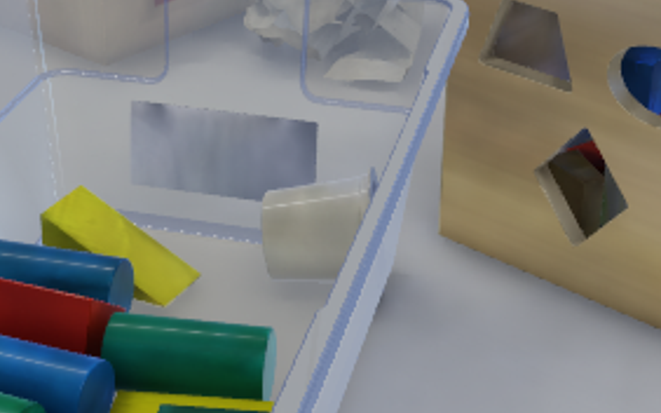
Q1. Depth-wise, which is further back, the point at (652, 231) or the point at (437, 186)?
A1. point at (437, 186)

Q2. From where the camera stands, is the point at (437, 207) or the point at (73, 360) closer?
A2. point at (73, 360)

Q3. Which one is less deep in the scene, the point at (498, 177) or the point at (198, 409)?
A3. point at (198, 409)

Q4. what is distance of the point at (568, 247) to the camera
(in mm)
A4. 625

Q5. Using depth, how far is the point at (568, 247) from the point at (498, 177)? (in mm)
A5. 42

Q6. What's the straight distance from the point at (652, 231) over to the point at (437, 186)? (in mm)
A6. 144

